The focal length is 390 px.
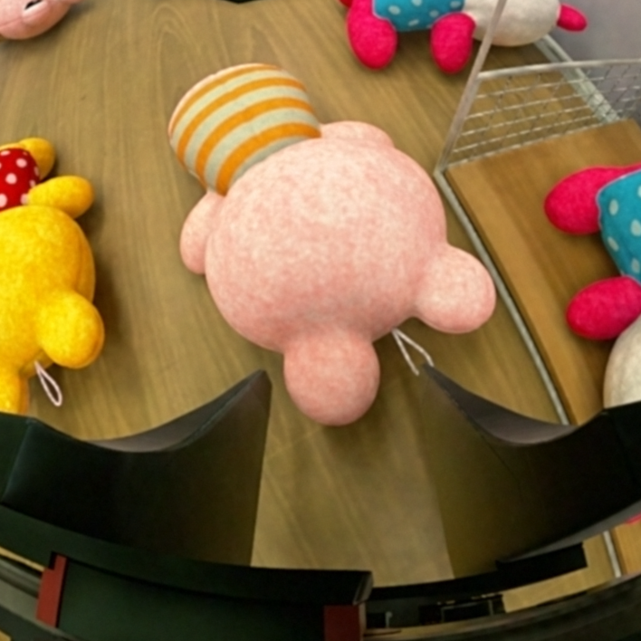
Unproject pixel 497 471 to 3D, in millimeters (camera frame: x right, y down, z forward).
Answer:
(32, 29, 63)

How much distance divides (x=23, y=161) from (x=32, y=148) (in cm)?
2.9

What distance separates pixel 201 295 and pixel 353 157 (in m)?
0.119

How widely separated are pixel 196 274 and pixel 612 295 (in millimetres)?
221

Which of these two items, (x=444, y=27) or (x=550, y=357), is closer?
(x=550, y=357)

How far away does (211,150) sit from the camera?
0.164 m

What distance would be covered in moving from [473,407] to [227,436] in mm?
68

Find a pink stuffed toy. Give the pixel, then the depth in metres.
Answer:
[271,238], 0.130 metres

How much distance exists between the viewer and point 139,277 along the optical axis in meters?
0.216

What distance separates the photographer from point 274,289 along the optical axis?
13.2 cm

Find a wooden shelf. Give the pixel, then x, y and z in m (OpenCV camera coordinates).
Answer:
(541,270), at (0.119, -0.025, 0.182)

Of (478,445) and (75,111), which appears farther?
(75,111)

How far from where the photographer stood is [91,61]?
0.270 meters

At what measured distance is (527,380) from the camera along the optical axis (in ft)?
0.621

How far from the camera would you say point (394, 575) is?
6.81 inches

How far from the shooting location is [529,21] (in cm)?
18.6

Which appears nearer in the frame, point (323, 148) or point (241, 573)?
point (241, 573)

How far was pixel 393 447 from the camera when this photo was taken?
188 mm

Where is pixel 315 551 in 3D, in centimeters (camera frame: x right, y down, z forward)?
(-0.5, 12.2, 17.9)
